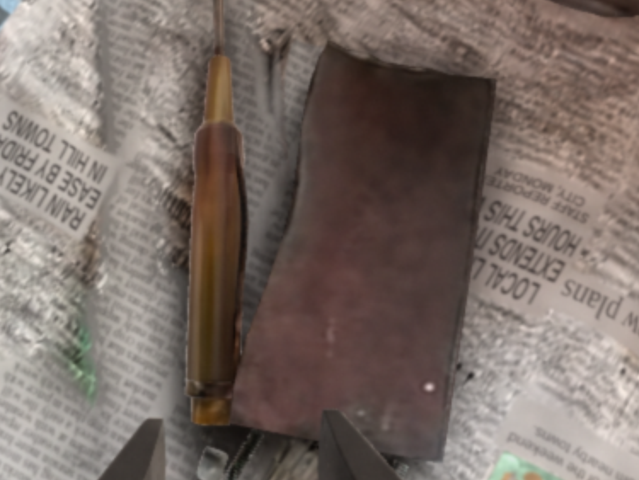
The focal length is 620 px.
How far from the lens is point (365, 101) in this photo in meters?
0.162

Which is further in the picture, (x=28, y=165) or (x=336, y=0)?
(x=336, y=0)

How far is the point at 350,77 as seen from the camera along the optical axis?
162mm

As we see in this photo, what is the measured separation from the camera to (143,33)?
170 millimetres

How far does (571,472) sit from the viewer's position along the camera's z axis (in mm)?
165

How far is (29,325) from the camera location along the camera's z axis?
0.152m

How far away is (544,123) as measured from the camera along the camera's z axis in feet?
0.596

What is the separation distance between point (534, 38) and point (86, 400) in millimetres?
157

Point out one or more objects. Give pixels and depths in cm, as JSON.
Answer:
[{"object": "dark brown strip", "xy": [324, 336], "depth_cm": 15.0}, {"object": "amber screwdriver", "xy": [215, 378], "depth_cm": 14.3}]

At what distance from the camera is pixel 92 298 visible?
0.509ft

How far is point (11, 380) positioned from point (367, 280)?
92 millimetres

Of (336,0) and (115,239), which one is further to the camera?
(336,0)

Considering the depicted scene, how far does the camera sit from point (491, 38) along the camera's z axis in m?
0.184

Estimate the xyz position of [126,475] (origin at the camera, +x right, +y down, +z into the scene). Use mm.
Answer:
(-27, 33, 86)

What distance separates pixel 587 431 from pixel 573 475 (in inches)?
0.45

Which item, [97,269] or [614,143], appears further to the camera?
[614,143]

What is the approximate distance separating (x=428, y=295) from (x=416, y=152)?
0.119ft

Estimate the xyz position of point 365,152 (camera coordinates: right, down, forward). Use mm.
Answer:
(11, -22, 159)
